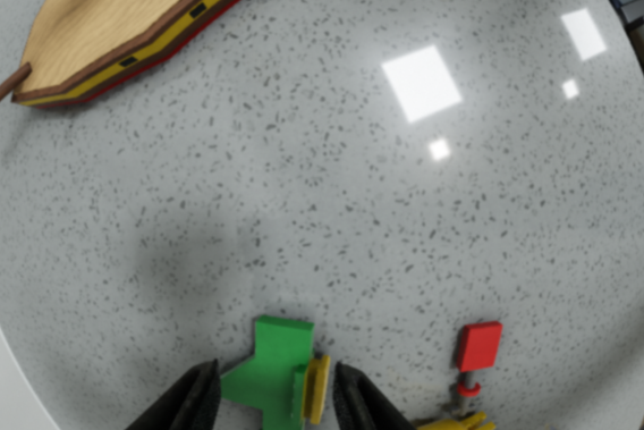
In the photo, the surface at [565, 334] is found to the right of the gripper.
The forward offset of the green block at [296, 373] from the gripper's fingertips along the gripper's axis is 1.4 centimeters.
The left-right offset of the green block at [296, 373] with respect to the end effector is 0.7 centimeters right.
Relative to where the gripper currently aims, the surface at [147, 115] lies 6.5 centimeters left and 10.2 centimeters up.
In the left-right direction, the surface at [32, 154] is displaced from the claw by 16.2 centimeters left.
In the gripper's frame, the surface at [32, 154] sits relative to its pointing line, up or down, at 8.5 centimeters up.
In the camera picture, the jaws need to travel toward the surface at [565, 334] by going down.
